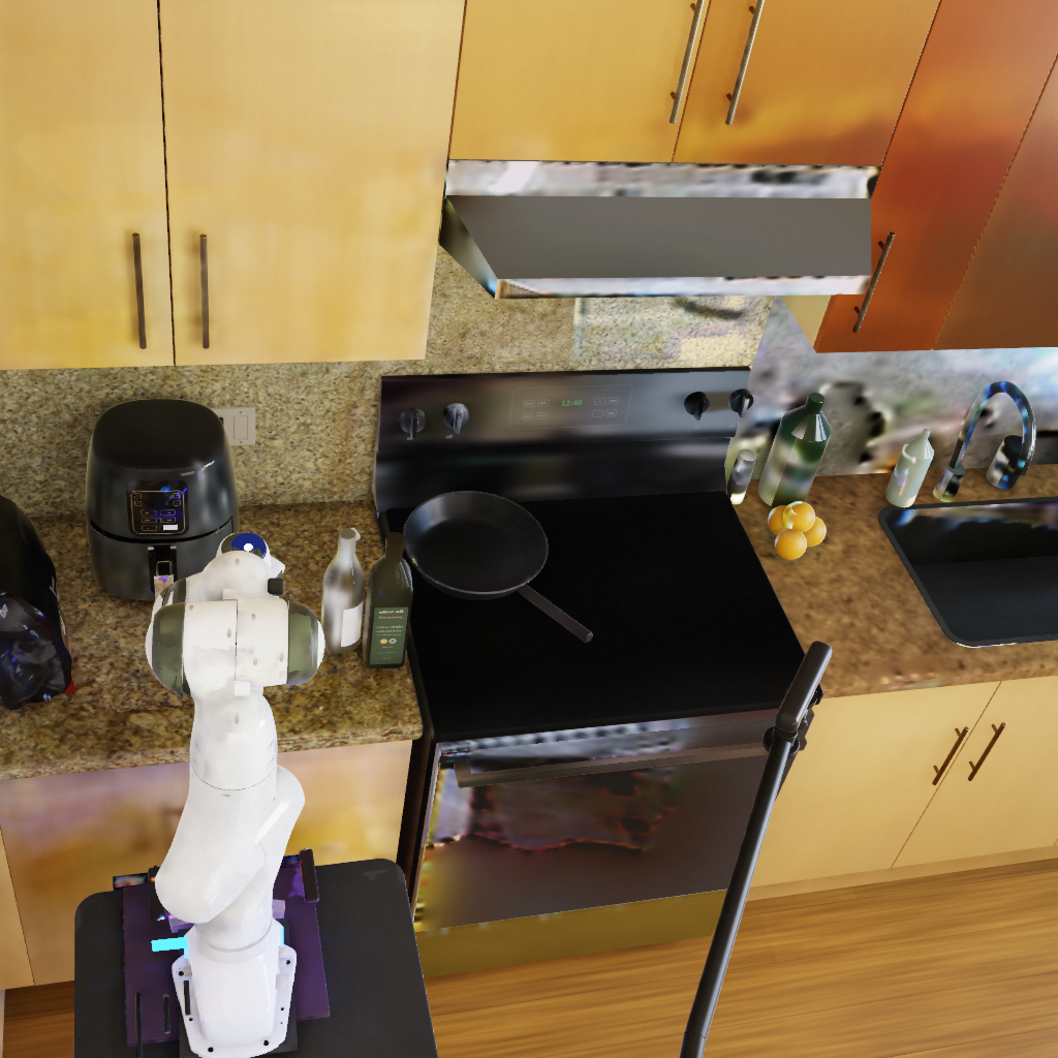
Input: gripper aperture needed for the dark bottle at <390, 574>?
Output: About 0.08 m.
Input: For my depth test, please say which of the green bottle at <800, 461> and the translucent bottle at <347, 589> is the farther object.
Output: The green bottle.
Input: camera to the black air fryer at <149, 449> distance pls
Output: About 2.38 m.
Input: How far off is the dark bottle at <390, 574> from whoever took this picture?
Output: About 2.35 m.
